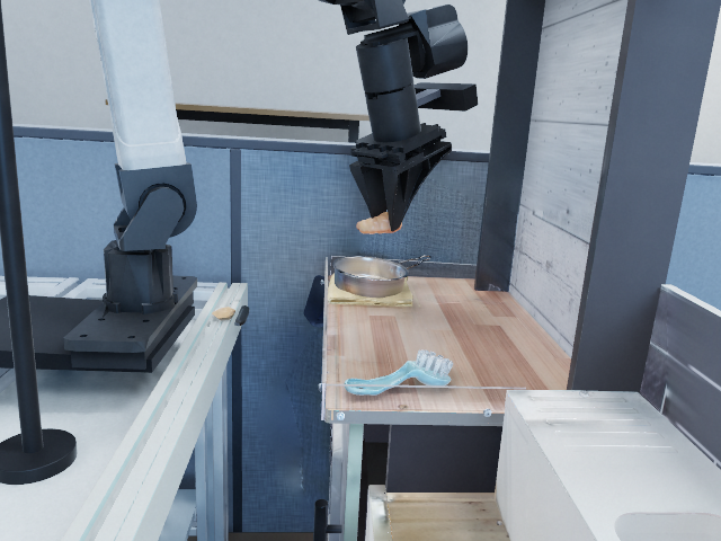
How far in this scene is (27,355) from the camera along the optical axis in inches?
16.88

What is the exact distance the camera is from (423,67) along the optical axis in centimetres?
65.1

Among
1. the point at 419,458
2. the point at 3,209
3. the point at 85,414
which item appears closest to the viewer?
the point at 3,209

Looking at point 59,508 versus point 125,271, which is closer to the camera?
point 59,508

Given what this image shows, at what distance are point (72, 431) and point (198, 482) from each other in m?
0.368

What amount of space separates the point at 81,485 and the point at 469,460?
0.976 ft

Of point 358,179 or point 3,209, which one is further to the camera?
point 358,179

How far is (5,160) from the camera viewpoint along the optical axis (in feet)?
1.280

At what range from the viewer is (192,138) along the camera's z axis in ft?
2.628

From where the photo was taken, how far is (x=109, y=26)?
19.79 inches

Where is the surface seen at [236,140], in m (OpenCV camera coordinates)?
(-0.170, -0.178, 0.804)

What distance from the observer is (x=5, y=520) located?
39.5cm

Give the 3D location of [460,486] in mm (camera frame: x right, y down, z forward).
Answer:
(84, 182, 489)

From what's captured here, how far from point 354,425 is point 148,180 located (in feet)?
0.943

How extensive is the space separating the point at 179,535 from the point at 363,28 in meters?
0.675

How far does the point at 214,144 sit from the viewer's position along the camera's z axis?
805 millimetres

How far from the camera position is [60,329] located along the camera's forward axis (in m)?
0.571
